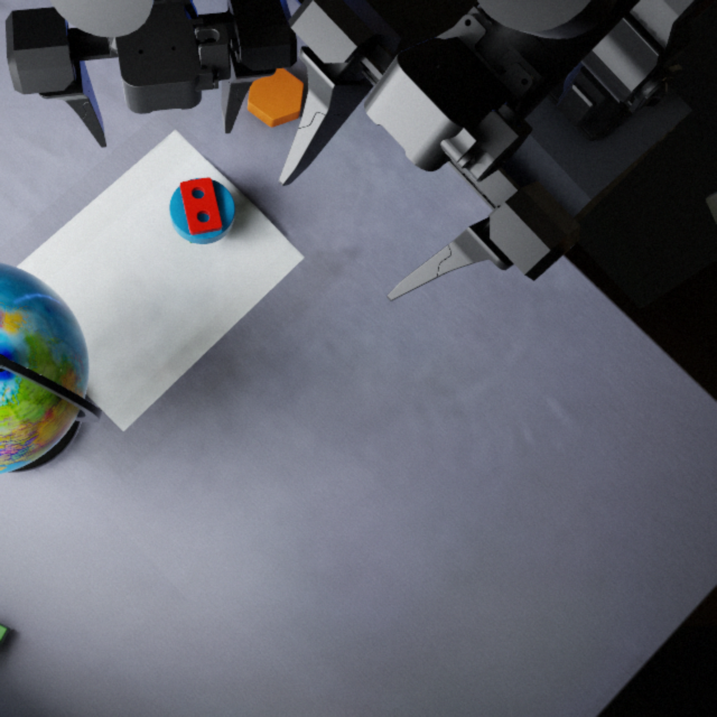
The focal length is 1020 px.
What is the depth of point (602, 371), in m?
0.874
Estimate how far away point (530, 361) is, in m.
0.867
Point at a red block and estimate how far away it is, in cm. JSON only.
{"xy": [197, 208], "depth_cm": 80.3}
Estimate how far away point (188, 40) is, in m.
0.626
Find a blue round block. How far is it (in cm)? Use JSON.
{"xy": [221, 194], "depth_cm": 81.6}
